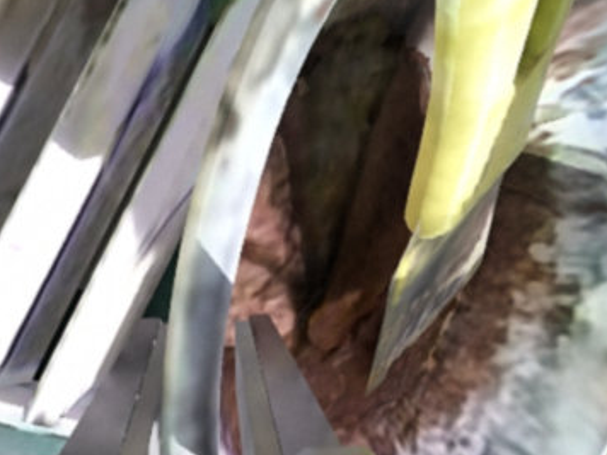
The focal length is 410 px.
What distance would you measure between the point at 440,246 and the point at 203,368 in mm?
100

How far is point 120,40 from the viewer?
159 millimetres

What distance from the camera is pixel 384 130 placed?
0.155 metres

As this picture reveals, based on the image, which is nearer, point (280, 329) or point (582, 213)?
point (280, 329)

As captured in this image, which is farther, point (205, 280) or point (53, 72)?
point (53, 72)

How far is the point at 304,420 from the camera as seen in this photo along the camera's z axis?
1.89 inches

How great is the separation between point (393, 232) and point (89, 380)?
147 millimetres

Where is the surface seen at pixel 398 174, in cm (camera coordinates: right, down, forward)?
(3.1, -1.7, 16.2)

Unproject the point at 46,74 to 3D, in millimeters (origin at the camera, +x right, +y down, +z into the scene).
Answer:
(-104, -61, 157)

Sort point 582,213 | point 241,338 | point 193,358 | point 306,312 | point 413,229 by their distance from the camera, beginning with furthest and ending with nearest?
1. point 582,213
2. point 306,312
3. point 413,229
4. point 241,338
5. point 193,358

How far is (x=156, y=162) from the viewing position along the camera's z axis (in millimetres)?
171

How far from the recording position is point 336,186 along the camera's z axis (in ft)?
0.468

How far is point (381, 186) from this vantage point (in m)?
0.157

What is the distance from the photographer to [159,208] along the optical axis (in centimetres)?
17.5

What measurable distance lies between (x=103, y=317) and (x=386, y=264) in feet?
0.386

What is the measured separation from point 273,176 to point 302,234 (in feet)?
0.069

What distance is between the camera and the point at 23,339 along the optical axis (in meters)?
0.148
